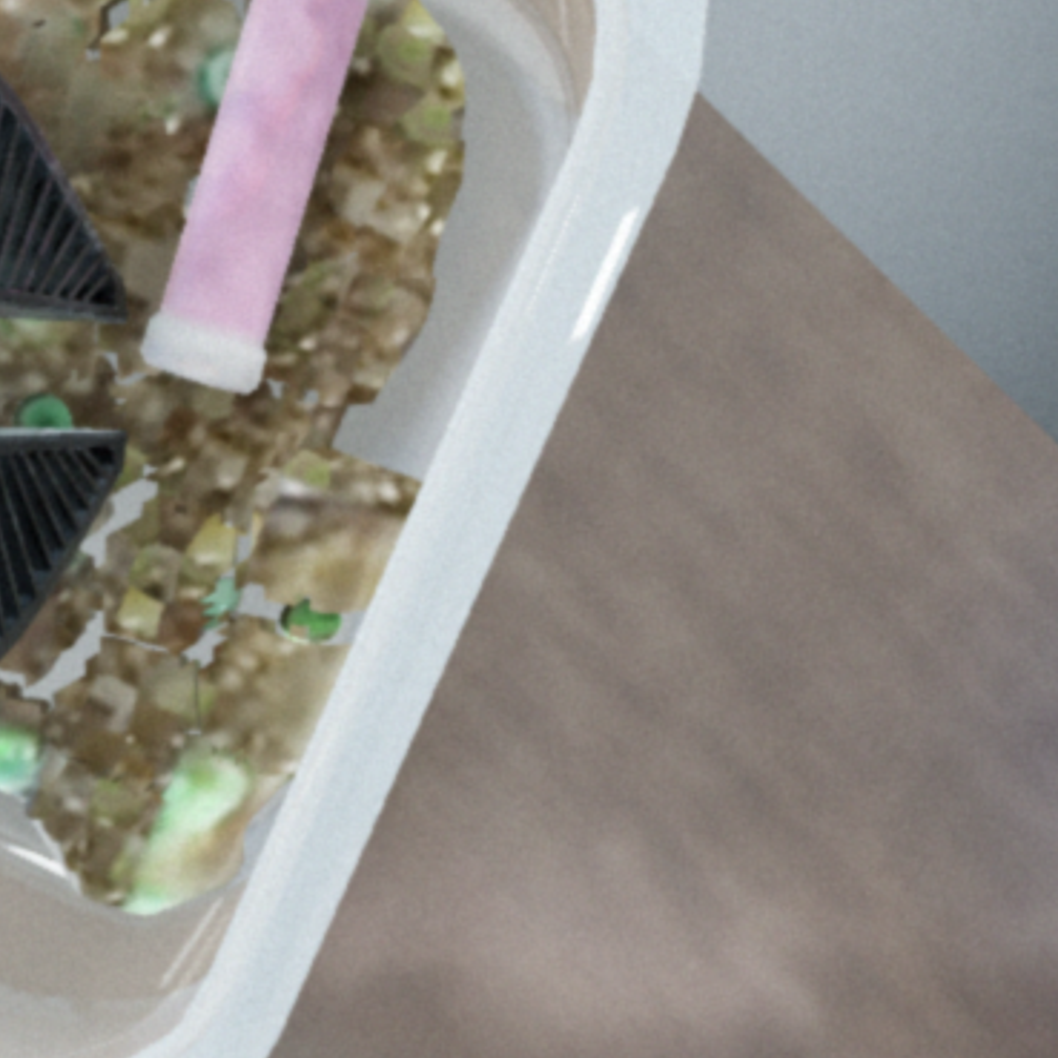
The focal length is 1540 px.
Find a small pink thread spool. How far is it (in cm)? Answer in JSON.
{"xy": [276, 70], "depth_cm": 17.5}
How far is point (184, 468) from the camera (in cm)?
19.5
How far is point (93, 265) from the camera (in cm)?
18.1
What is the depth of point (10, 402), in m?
0.197
